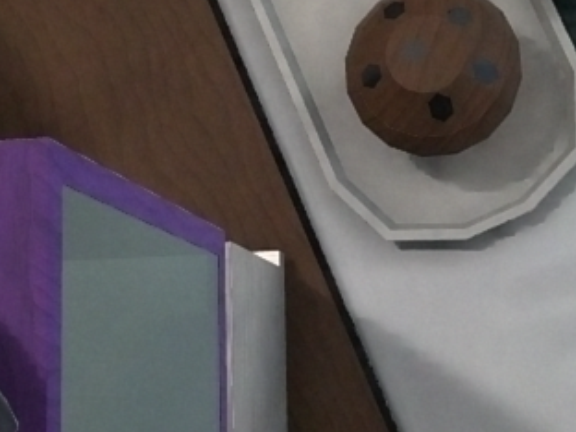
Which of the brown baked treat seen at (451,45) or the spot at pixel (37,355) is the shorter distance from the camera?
spot at pixel (37,355)
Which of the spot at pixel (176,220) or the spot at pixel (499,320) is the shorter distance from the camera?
spot at pixel (176,220)
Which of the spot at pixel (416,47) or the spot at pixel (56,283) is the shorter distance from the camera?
spot at pixel (56,283)
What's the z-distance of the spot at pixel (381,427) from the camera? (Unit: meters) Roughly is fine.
0.46
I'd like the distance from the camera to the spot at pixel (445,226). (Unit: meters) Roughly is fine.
0.46
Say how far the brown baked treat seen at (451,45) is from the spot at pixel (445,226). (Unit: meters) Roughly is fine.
0.06
